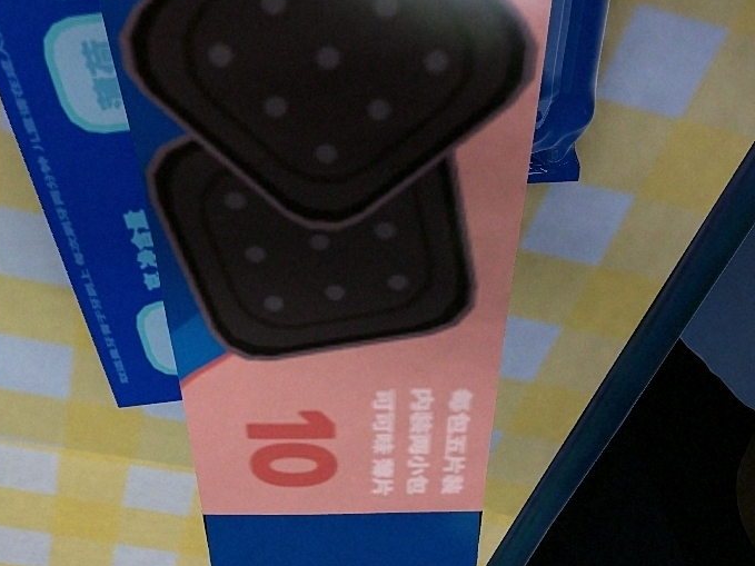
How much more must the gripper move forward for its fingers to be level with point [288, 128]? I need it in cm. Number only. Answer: 3.0
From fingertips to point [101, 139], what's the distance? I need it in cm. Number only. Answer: 13.3
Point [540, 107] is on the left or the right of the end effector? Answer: right
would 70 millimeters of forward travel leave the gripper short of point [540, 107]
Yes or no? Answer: yes
